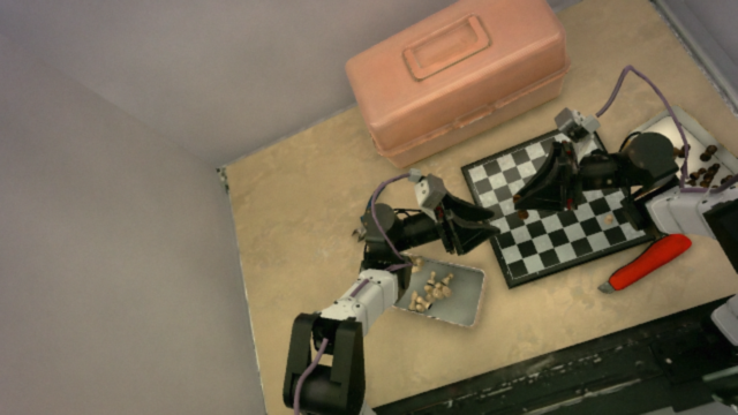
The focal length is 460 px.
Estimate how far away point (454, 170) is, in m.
1.044
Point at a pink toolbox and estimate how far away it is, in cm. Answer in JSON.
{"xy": [501, 43], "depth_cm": 86.0}
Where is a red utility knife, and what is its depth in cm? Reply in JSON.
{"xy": [656, 258], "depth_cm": 84.4}
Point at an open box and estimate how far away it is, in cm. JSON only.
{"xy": [466, 310], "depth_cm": 93.6}
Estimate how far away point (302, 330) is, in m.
0.601
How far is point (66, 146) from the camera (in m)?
0.814
